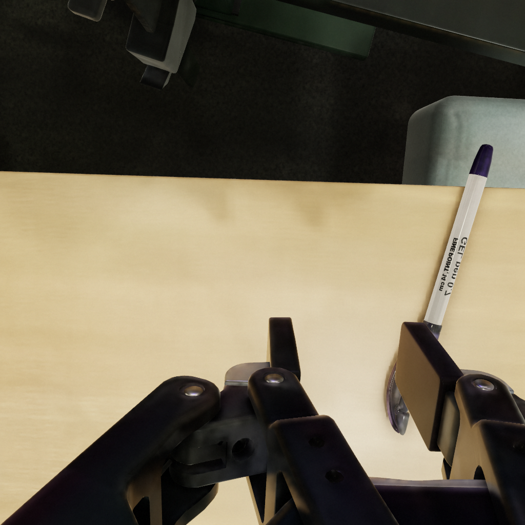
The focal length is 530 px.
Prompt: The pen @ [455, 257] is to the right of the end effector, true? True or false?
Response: true

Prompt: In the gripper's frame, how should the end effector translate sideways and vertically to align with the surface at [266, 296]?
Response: 0.022 m to the left, 0.017 m down

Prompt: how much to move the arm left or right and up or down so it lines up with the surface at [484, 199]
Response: 0.083 m to the right, 0.029 m up

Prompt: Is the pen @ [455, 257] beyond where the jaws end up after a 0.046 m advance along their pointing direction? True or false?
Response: true

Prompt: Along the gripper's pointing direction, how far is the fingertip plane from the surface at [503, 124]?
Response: about 0.386 m

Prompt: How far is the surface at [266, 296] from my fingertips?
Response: about 0.094 m

